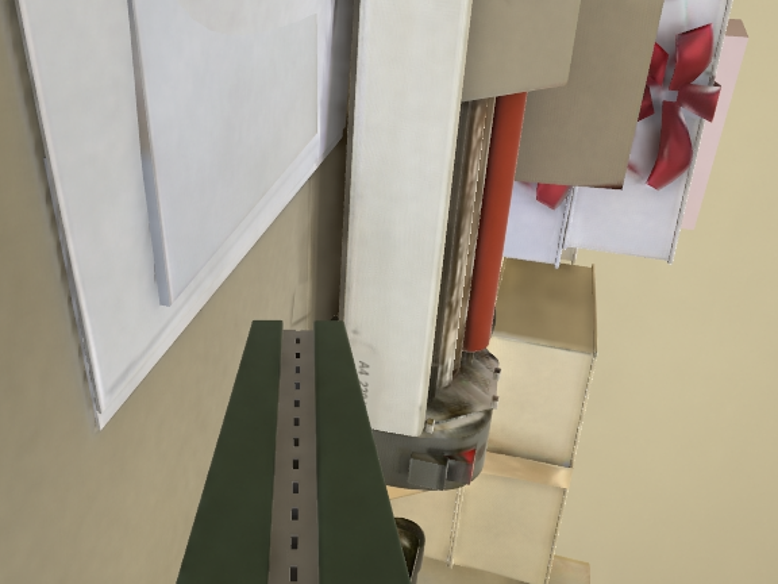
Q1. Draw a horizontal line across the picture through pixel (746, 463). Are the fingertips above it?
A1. Yes

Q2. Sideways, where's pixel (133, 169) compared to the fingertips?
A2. 0.045 meters to the left

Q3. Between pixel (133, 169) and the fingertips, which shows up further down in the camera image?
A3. The fingertips

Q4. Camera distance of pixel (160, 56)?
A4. Approx. 0.206 meters

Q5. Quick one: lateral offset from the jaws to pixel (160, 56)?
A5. 0.037 meters to the left

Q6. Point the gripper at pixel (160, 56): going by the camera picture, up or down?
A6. Up

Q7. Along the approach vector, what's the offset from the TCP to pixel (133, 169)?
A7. Approx. 0.099 meters

